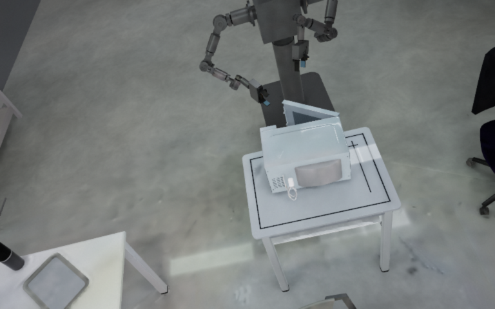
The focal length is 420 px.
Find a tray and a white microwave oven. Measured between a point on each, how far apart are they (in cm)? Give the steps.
Tray: pixel (57, 278), depth ≈ 237.5 cm
White microwave oven: pixel (314, 153), depth ≈ 218.1 cm
Offset across the image ≈ 159.5 cm
Depth offset = 237.5 - 218.1 = 19.4 cm
Straight-line distance = √(offset across the image² + depth offset²) = √(159.5² + 19.4²) = 160.7 cm
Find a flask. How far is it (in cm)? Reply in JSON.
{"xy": [15, 262], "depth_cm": 243.1}
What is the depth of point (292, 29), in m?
2.757
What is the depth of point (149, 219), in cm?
346.1
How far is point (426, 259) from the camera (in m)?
2.741
